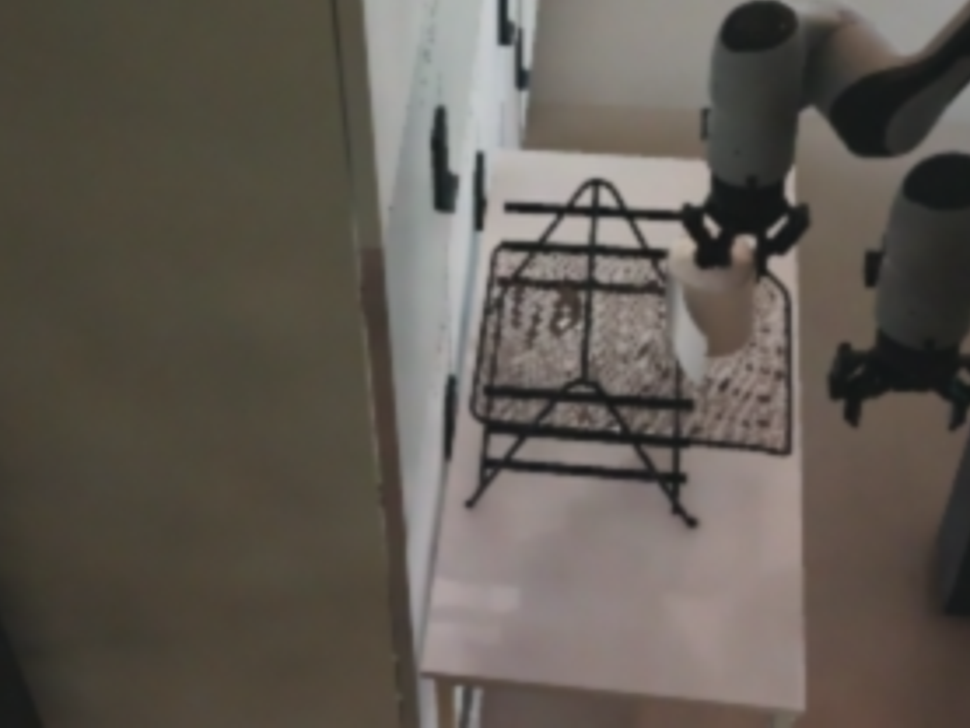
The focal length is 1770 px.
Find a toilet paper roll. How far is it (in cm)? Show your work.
Location: (730, 302)
Edges: (666, 311), (756, 311)
Size in the image = 756 - 666 = 90 px
Physical size ~ 9.5 cm
Distance = focal length * physical size / size in the image = 1770 * 9.5 / 90 = 186.8 cm
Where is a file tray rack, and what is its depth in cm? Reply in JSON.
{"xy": [502, 428], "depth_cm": 190.8}
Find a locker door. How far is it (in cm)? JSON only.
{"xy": [428, 190], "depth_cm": 174.8}
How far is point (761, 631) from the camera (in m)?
1.887
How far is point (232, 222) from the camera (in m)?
1.420
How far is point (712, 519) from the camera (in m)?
1.987
